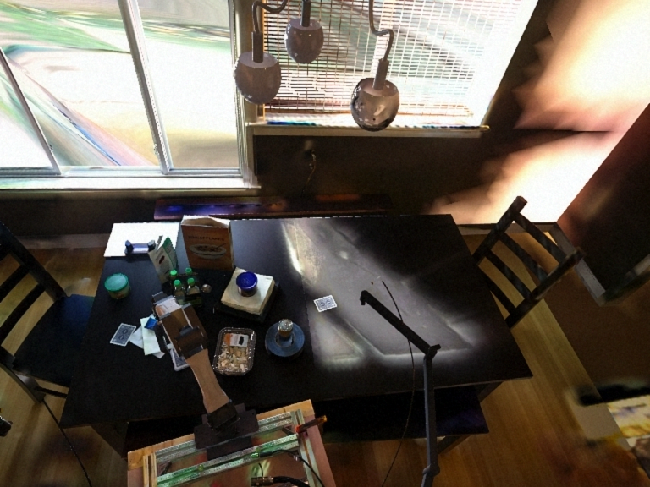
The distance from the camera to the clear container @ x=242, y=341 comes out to 1.51 m.
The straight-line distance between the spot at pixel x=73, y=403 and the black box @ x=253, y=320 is 0.67 m.
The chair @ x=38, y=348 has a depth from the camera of 1.75 m.
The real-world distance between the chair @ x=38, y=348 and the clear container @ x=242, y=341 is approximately 0.99 m.
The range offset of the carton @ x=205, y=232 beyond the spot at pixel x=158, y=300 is 0.25 m.
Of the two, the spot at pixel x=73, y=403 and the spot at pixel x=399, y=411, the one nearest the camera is the spot at pixel x=73, y=403.
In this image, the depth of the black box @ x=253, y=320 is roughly 1.61 m.
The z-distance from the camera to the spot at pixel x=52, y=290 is 1.86 m.
